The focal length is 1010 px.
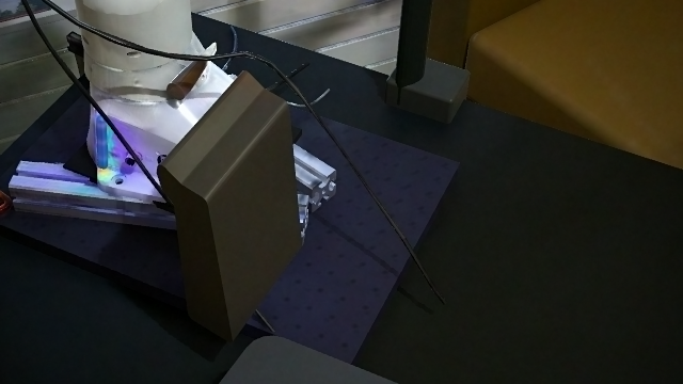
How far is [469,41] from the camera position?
1.874m

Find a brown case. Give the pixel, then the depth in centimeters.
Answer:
(231, 260), 87.0 centimeters

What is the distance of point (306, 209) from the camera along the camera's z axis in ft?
3.502

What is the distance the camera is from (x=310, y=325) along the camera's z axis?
100.0 centimetres

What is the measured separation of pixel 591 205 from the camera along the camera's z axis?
1.156 m

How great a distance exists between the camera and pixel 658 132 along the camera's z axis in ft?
5.477

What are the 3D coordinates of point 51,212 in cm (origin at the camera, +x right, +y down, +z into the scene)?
(-31.2, 2.2, 108.5)

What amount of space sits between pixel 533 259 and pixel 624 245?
0.107m

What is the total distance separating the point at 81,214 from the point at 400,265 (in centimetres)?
34.6

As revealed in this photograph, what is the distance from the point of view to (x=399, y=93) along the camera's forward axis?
1.244 metres

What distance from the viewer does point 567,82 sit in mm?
1752

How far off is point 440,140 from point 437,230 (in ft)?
0.484

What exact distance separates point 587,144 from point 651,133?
491 millimetres

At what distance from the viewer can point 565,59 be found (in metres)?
1.798

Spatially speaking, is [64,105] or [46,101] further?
[46,101]

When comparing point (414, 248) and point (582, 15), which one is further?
point (582, 15)

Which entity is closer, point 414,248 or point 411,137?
point 414,248

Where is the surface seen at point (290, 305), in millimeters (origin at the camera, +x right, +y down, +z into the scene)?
(-51, 115, 1017)
